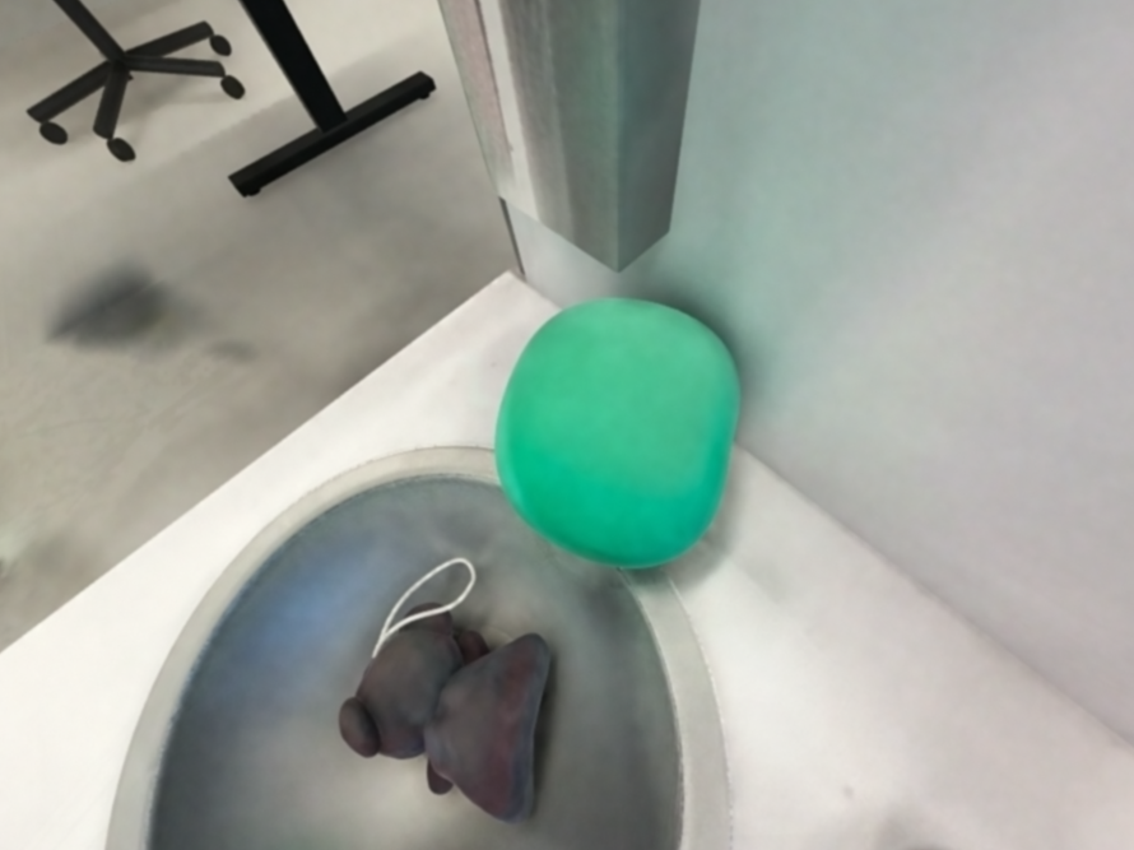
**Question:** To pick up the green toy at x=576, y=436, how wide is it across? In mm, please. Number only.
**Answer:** 52

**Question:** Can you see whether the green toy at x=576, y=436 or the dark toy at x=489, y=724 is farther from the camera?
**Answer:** dark toy

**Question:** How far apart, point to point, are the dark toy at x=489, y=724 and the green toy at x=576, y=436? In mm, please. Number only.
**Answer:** 98

